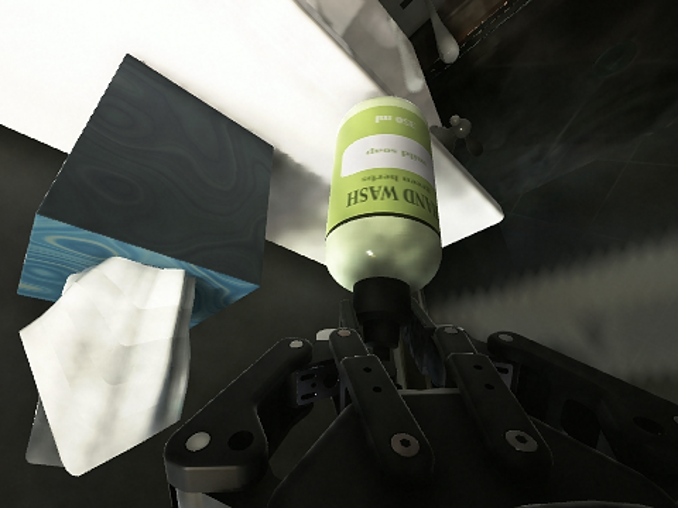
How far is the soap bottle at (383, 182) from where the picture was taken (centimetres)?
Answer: 15.9 centimetres or so.
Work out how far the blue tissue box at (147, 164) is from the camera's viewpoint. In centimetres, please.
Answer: It's about 17.5 centimetres away.
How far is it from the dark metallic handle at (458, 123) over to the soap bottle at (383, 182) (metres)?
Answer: Close to 0.259 metres.
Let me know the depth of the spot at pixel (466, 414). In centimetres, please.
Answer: Looks like 8.7 centimetres.
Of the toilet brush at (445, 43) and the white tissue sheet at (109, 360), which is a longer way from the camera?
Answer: That would be the toilet brush.
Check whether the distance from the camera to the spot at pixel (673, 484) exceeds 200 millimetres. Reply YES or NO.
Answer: NO.
